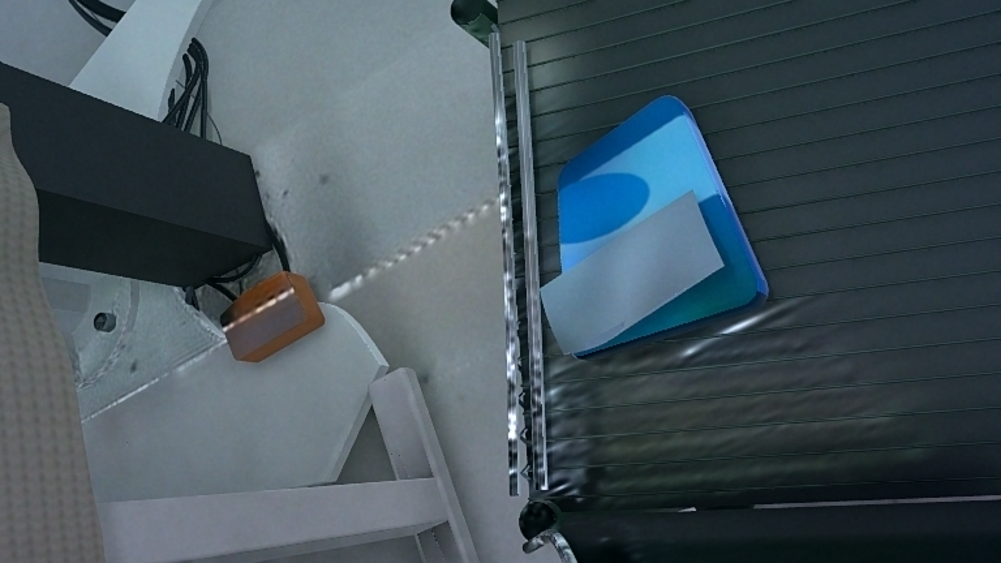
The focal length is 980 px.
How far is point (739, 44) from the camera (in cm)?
57.5
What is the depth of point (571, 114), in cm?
61.7
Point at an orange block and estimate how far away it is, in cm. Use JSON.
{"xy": [253, 312], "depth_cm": 121.1}
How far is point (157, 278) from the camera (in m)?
1.26
